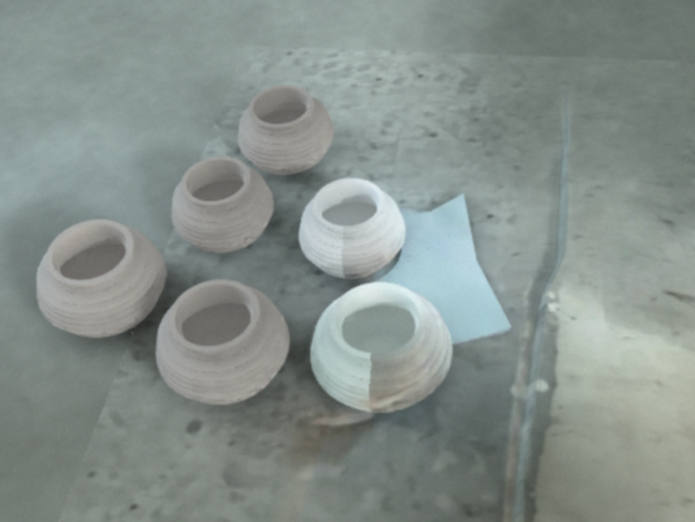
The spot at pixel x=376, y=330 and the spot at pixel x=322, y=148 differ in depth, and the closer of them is the spot at pixel x=376, y=330.
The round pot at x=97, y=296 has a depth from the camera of ninety centimetres.
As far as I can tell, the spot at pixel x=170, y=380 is eighty-six centimetres from the camera.
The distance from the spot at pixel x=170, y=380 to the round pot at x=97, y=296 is eleven centimetres.
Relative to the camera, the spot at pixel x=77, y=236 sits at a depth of ninety-five centimetres.
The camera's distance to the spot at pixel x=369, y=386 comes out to eighty-two centimetres.
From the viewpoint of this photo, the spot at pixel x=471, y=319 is ninety-two centimetres away.
